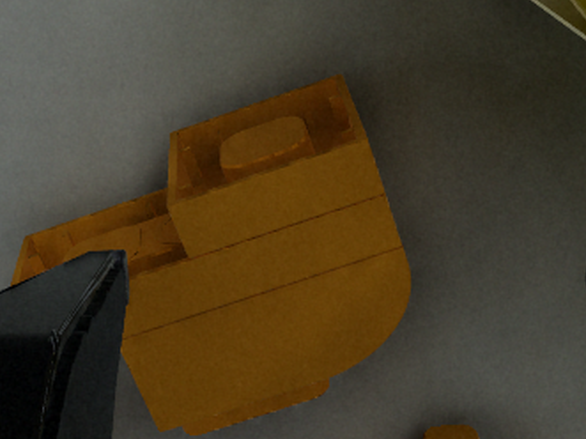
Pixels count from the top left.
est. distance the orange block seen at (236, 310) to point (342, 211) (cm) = 2
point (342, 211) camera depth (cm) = 17
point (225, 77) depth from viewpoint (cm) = 19
